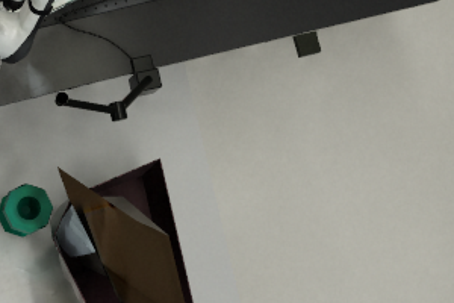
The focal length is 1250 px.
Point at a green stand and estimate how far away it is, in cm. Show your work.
Location: (29, 202)
Opposite edges: (14, 189), (35, 231)
Span in the image = √((35 - 14)² + (231 - 189)²) = 47 px
Real span ≈ 12.7 cm
Distance = focal length × real span / span in the image = 1250 × 12.7 / 47 = 337.8 cm
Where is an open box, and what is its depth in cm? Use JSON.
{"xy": [141, 255], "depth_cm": 304.5}
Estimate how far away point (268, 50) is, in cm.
374.9
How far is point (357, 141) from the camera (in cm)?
374.6
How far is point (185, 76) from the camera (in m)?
3.697
